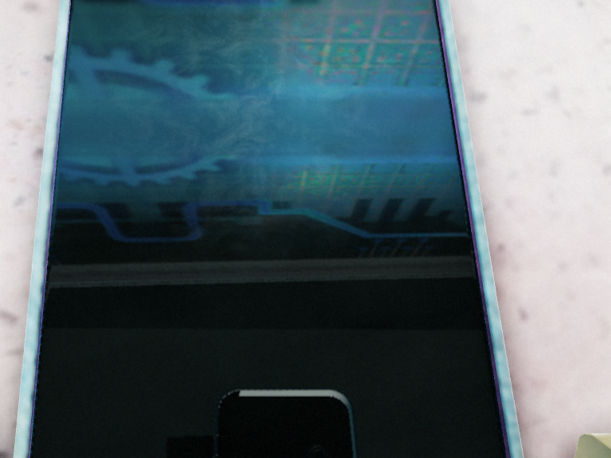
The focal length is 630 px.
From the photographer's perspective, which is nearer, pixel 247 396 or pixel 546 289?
pixel 247 396

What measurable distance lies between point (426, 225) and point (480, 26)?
5.4 cm

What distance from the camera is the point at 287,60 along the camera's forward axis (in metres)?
0.115

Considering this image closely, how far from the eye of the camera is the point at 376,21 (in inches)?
4.70

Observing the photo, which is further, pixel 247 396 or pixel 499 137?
pixel 499 137

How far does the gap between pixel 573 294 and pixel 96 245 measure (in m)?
0.084

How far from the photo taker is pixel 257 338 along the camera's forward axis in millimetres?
97

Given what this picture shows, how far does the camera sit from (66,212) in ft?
0.334

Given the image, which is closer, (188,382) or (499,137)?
(188,382)

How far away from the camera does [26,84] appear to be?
0.121 meters

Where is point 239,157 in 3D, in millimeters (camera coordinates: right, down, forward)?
(-11, -12, 107)

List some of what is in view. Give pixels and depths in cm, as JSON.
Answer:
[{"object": "light blue phone case", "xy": [29, 383], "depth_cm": 9.2}]

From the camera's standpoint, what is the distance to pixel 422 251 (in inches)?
4.09

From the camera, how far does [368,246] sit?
10.3 centimetres

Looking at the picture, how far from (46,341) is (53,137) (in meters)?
0.035

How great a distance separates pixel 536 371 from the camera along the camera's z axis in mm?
109

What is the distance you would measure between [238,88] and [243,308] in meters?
0.040

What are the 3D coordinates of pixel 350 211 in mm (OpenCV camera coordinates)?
(8, -3, 105)
